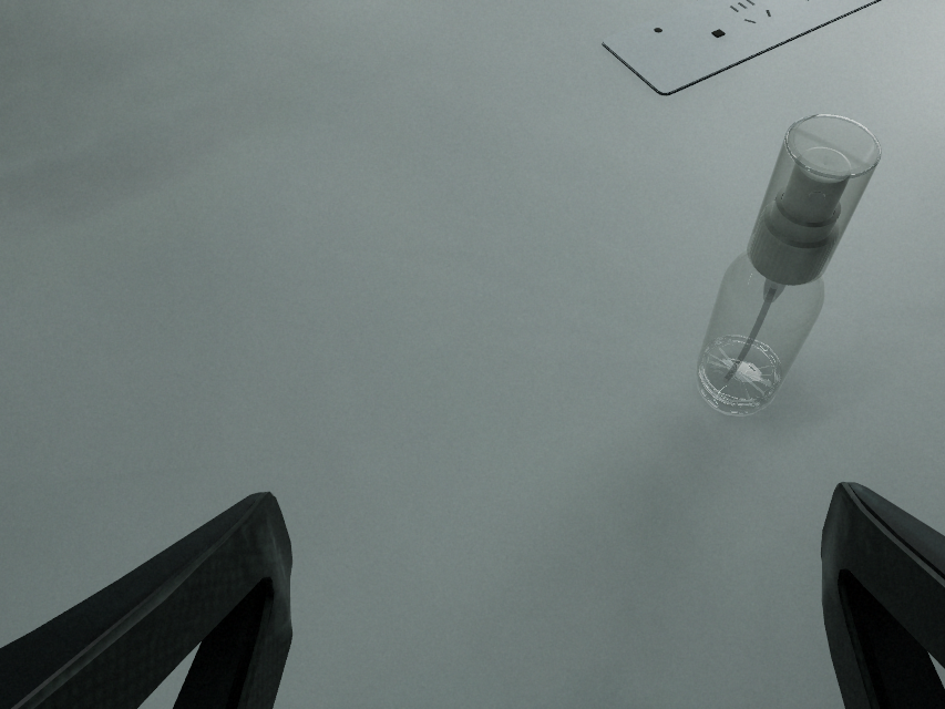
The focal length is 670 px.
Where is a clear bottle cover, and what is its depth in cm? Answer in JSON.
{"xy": [782, 240], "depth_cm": 17.9}
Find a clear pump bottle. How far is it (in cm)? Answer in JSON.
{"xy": [750, 359], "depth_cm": 21.8}
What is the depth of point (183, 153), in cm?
34.1
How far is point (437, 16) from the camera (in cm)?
40.3
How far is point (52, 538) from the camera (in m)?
0.235
